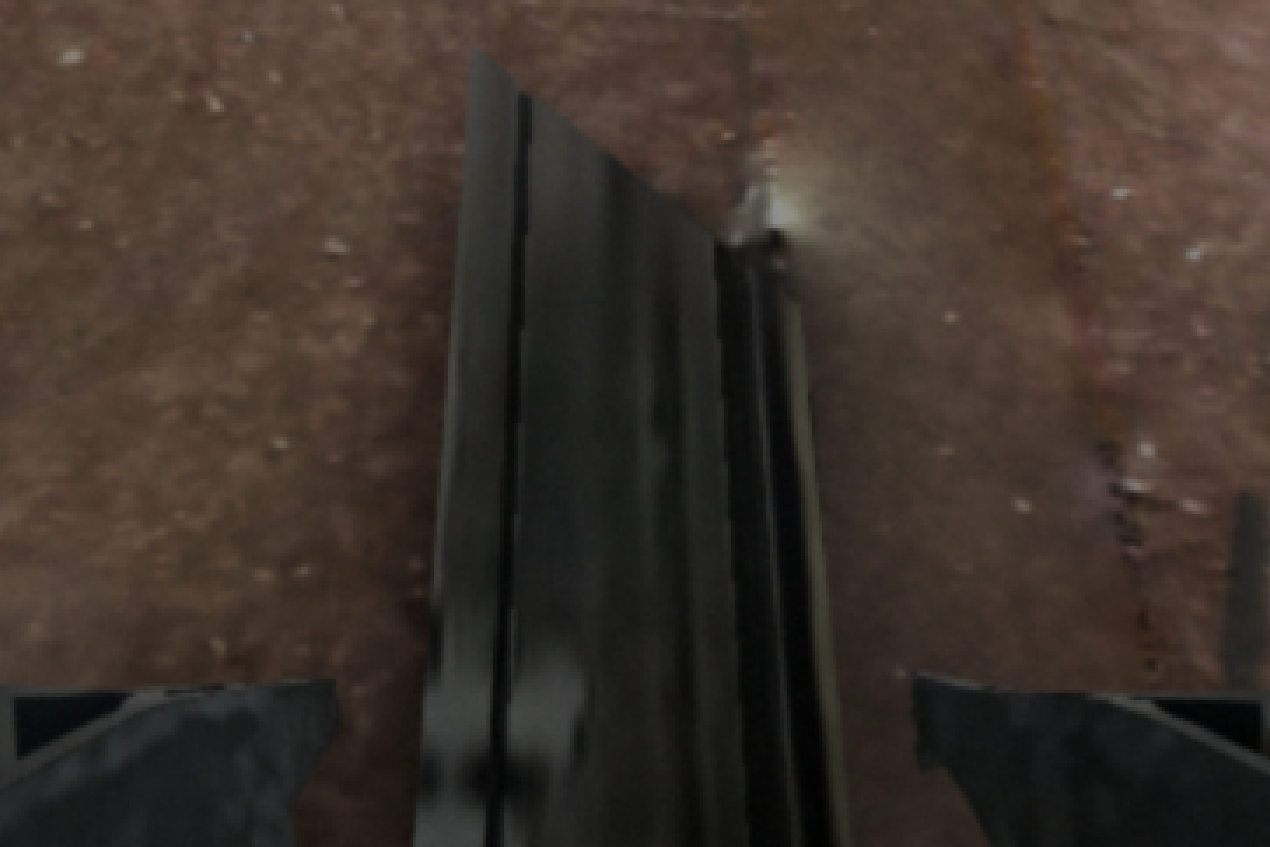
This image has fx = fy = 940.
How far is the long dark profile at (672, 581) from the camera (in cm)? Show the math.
Actual size: about 4.4 cm
Endpoints: (433, 581), (824, 581)
Size in the image = 824 - 433 = 391 px
Distance from the camera = focal length * actual size / size in the image = 940 * 4.4 / 391 = 10.6 cm
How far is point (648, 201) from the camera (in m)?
0.125
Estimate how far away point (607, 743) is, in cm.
9.8
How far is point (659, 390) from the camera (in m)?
0.114
